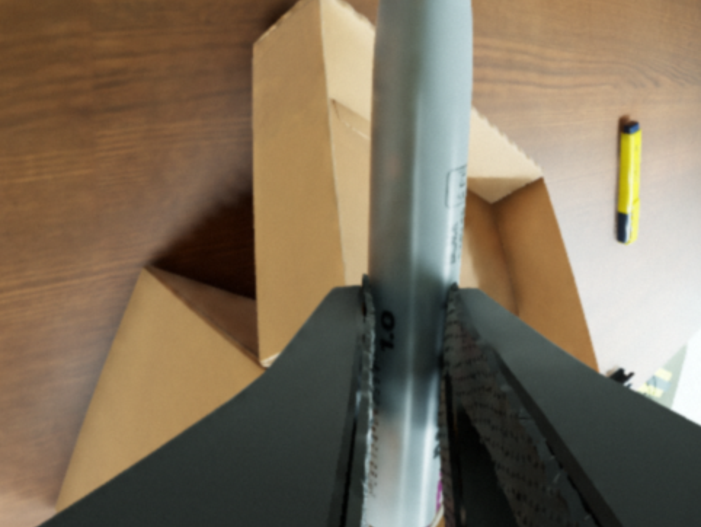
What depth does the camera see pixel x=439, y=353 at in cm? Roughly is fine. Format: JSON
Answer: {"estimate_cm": 8}
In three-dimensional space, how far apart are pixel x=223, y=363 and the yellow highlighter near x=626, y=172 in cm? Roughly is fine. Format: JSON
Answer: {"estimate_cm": 43}
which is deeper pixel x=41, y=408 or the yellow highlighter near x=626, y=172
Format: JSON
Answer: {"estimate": "yellow highlighter near x=626, y=172"}
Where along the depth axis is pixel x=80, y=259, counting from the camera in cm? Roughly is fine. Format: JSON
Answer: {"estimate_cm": 24}
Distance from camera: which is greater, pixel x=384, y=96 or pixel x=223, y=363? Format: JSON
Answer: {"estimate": "pixel x=223, y=363"}
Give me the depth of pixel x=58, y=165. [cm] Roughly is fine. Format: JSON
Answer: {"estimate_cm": 22}
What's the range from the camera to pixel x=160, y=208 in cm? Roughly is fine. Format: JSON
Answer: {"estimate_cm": 25}
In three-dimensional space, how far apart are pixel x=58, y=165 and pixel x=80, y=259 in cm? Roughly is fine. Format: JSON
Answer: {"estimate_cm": 4}
